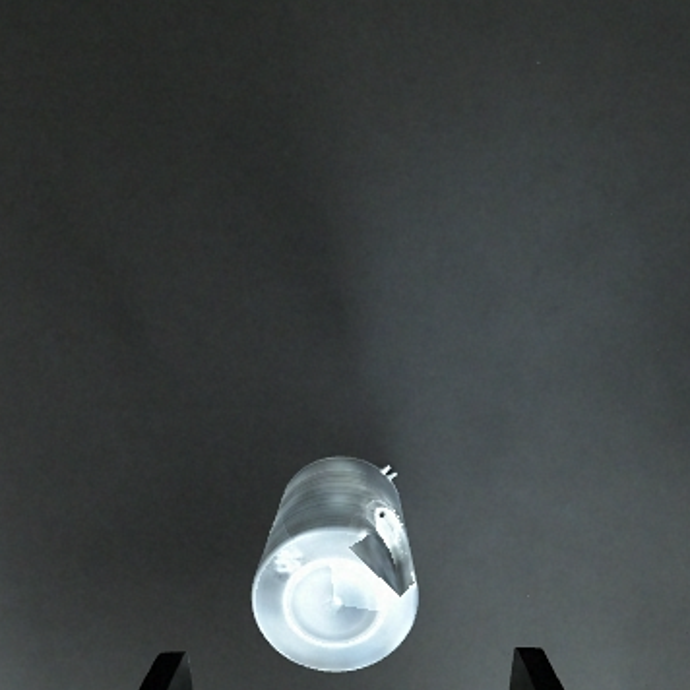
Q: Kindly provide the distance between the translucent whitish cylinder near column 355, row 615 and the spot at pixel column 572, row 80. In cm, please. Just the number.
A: 21.8
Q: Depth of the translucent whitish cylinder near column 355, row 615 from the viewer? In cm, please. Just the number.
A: 10.4
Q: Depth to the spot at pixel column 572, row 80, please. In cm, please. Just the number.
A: 13.0
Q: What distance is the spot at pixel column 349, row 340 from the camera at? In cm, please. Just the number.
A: 14.5
